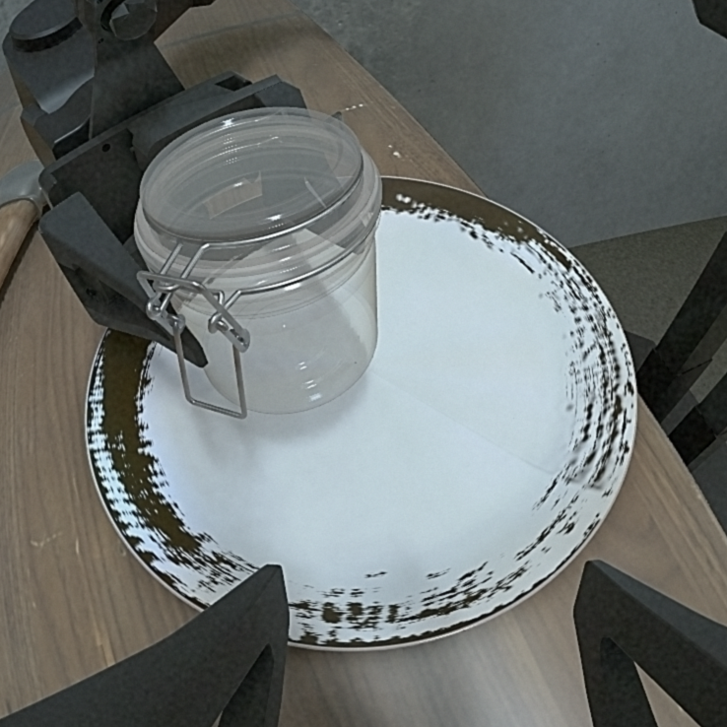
straight-line distance the hammer at 15,201 to the clear container at 276,327: 30.7 cm.
depth to the spot at pixel 605,534: 19.5 cm.
distance between the spot at pixel 415,408 and the spot at pixel 47,191: 18.2 cm.
the clear container at 276,327 camera distance: 15.6 cm.
the hammer at 15,201 range from camera: 31.9 cm.
foreground pick, the spot at pixel 47,191 vs the spot at pixel 113,352: The spot at pixel 47,191.
the spot at pixel 695,522 / the spot at pixel 605,534 distance: 4.8 cm.
